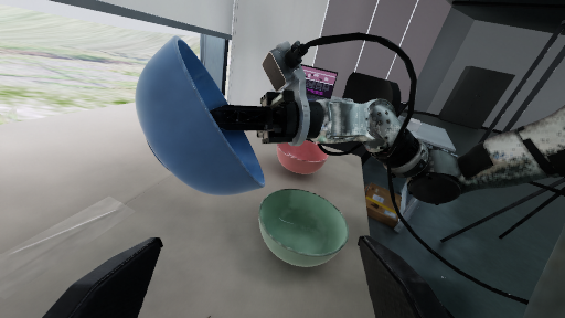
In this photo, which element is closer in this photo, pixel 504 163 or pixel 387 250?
pixel 387 250

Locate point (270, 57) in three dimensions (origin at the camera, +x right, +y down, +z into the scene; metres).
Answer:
(-0.013, -0.117, 0.242)

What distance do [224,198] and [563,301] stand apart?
16.69 inches

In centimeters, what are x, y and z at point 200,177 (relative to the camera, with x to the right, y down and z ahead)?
(-5.3, 1.2, 13.4)

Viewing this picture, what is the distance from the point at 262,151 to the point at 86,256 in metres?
0.411

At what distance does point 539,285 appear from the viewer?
0.234 m

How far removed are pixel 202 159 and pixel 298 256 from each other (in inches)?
7.27

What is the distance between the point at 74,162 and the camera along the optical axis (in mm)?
394

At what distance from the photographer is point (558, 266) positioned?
20.5 cm

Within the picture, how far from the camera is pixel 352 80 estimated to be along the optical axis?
3.889 ft

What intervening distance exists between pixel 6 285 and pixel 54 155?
0.283 m

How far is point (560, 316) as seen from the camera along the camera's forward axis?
19.6 cm

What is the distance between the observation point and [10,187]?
1.040 ft

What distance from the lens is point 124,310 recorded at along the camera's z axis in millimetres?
67

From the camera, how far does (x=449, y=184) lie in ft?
0.946

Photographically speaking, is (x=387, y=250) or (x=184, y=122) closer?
(x=387, y=250)

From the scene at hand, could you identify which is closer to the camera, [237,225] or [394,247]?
[237,225]

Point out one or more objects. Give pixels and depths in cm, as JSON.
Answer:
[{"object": "green bowl", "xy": [298, 239], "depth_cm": 33.6}, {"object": "blue bowl", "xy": [176, 116], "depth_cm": 11.6}]
